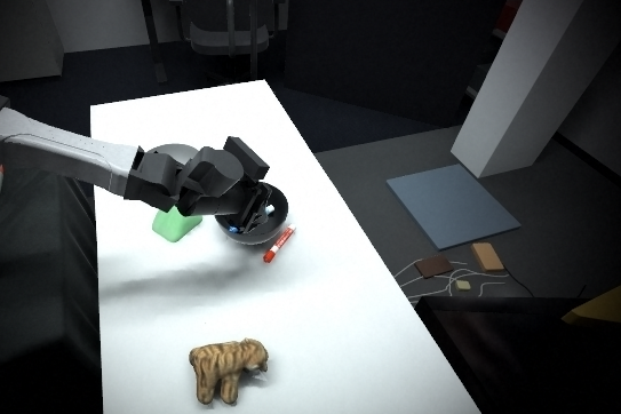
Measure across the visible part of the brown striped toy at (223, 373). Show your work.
Actual size: about 11.7 cm
Edge pixels: (196, 378), (267, 365)
Apparent size = sqrt((267 - 196)^2 + (378 - 365)^2) = 72 px
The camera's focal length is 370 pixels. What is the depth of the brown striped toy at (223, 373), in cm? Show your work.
Distance from the camera = focal length * actual size / apparent size = 370 * 11.7 / 72 = 60.1 cm
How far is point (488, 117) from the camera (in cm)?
199.1
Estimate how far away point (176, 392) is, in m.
0.635
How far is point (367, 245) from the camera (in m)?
0.864
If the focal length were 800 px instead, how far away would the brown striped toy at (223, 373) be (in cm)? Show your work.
Distance from the camera = focal length * actual size / apparent size = 800 * 11.7 / 72 = 130.0 cm
